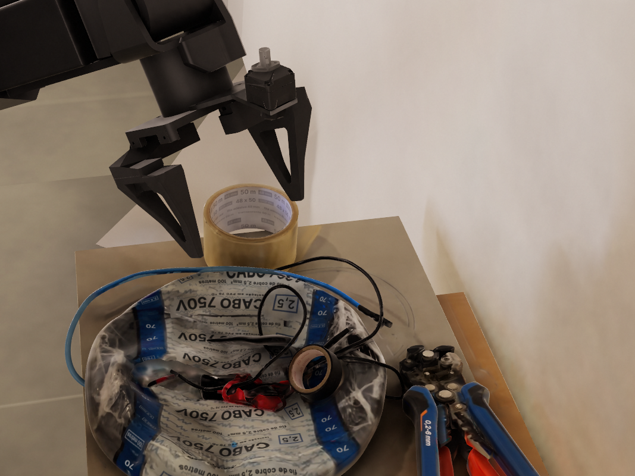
Query: From where this photo was taken, how far away is the spot at (425, 51)?
Result: 105.8 cm
Query: The spot at (4, 372) or the spot at (36, 95): which one is farther away from the camera?
Result: the spot at (4, 372)
Query: Find the real distance, not the image one, between the blue cable located at (74, 323) and the black electrical tape roll located at (294, 367).
Result: 18.5 cm
Query: How far is it from the blue-handled wire stripper located at (466, 401) over to the spot at (254, 152)?
Result: 123.0 cm
Query: Find the depth of the blue-handled wire stripper located at (466, 401).
Result: 84.3 cm
Query: Depth to the blue cable located at (74, 323), please.
Result: 87.8 cm
Query: how about the spot at (68, 210), is it farther than 330 cm from the camera
Result: no
